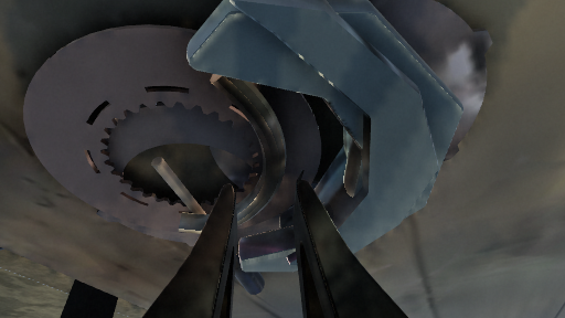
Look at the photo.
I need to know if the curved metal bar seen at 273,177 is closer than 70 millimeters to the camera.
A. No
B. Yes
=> A
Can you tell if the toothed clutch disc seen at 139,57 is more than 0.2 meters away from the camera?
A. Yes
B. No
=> B
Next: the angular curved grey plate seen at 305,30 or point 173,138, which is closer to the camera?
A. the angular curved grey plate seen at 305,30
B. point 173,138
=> A
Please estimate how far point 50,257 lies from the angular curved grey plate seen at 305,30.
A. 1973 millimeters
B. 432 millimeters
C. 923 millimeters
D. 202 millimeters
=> D
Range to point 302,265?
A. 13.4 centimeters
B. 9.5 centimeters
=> B
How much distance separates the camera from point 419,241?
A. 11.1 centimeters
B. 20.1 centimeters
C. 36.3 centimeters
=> B
